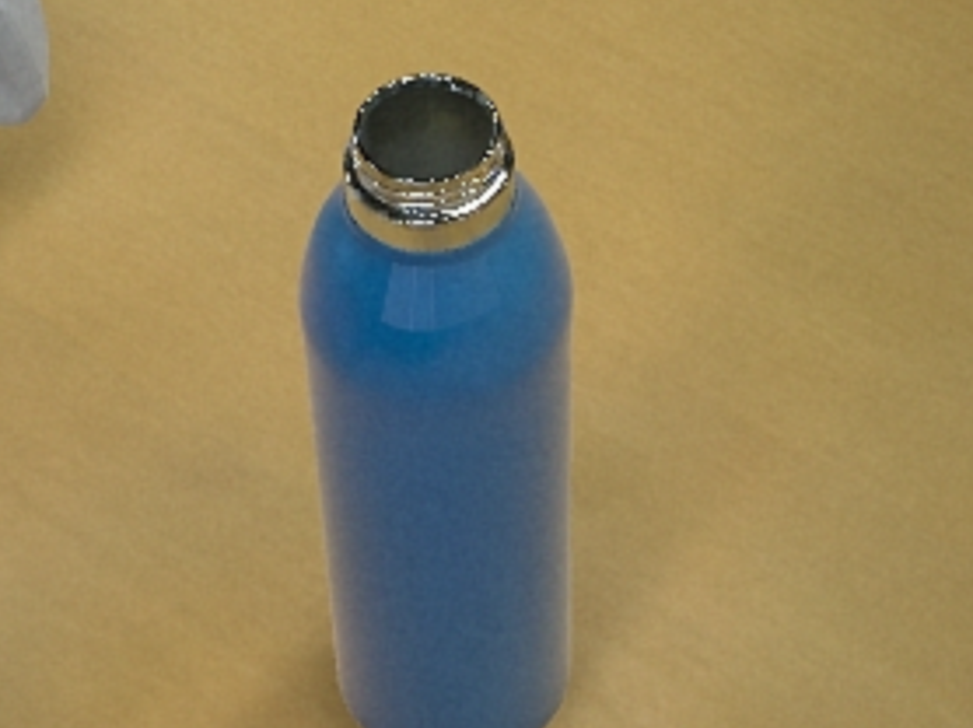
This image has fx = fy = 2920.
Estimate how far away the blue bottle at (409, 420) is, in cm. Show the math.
True span ≈ 6.5 cm
Opposite edges: (312, 420), (570, 420)
Span in pixels = 570 − 312 = 258 px
Depth = focal length × true span ÷ span in pixels = 2920 × 6.5 ÷ 258 = 73.6 cm
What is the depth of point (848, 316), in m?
0.924
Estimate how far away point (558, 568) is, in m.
0.785
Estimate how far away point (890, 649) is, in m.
0.852
